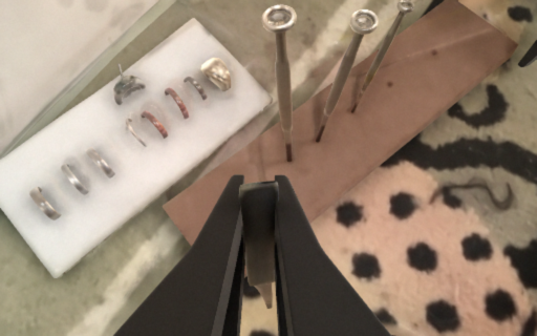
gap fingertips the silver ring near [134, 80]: 6.9 in
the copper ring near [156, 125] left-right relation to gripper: Left
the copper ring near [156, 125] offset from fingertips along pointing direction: 4.6 in
